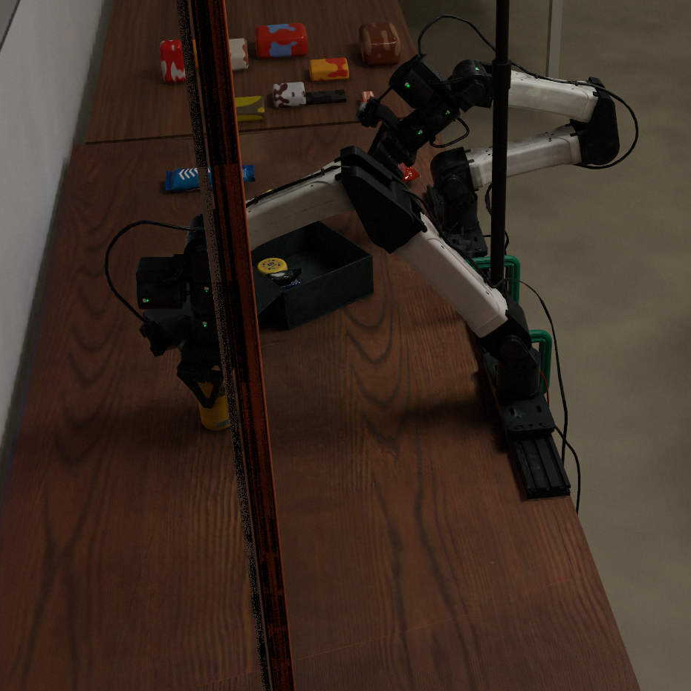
> distance camera the surface at column 475, row 584
[m]
1.53 m
> Where along the depth axis is the surface at column 48, row 408, counting from the camera, in m?
1.87 m
> Please identify which of the blue cookie pack at pixel column 185, row 177 and the red blue block at pixel column 285, row 41 is nearest the camera.
The blue cookie pack
> Verify: the surface at column 135, row 96 has smaller depth from the camera than the surface at column 174, row 597.
Nope
> If I'm looking through this camera, how far away is the small white brown block at pixel column 287, row 99, in m?
2.73 m
> Tell me the distance from the camera to the surface at column 536, row 663. [m]
1.42 m
